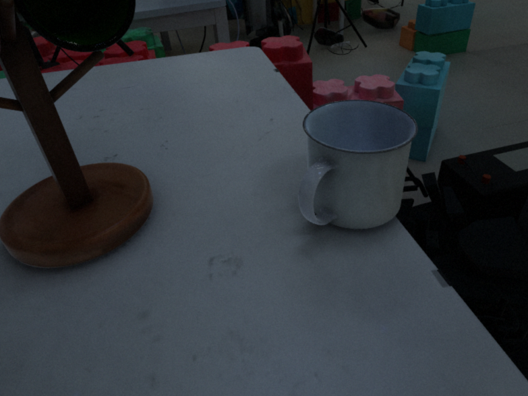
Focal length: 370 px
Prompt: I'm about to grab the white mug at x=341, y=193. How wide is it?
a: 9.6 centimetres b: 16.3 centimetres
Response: a

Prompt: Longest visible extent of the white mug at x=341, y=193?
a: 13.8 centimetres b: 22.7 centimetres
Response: a

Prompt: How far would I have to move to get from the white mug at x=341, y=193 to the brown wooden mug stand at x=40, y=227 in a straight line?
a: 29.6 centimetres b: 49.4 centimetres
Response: a

